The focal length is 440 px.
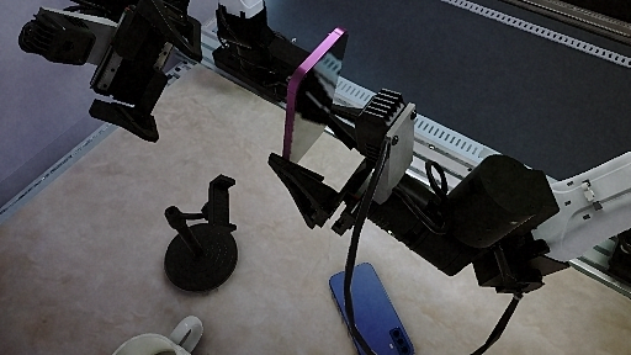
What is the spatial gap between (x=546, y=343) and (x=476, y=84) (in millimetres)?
492

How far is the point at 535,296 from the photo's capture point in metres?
0.632

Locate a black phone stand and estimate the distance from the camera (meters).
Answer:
[211,259], 0.666 meters

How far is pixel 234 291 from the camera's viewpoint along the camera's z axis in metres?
0.657

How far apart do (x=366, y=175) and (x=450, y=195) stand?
2.90 inches

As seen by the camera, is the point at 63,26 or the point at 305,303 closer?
the point at 63,26

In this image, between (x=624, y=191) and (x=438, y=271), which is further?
(x=438, y=271)

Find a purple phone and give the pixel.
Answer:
[303,132]

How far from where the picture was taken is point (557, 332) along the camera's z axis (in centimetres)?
60.4

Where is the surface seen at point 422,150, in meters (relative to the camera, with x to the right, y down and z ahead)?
(0.192, -0.048, 0.783)

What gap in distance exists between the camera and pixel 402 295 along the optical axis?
0.642 metres

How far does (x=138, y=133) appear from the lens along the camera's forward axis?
44.8 cm

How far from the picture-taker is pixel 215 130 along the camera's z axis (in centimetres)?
83.2

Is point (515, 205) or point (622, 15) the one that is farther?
point (622, 15)

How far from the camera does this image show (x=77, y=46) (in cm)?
41.4

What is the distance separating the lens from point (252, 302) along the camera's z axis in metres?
0.646

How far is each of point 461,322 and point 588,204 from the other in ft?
1.031

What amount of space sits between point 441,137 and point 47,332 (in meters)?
0.710

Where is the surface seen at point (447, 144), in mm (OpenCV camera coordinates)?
(240, -59, 789)
